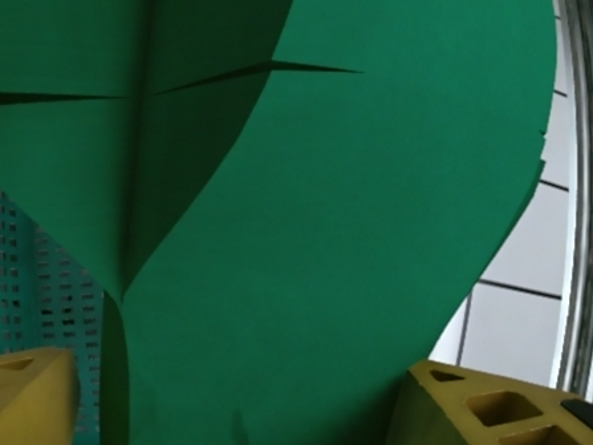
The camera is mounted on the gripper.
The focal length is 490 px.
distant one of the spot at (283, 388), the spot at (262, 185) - the spot at (283, 388)
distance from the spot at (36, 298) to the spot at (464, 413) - 13 inches
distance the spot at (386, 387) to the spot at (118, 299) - 2 inches
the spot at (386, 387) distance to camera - 3 inches
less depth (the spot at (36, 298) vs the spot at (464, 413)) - the spot at (464, 413)
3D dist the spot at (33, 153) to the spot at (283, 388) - 2 inches
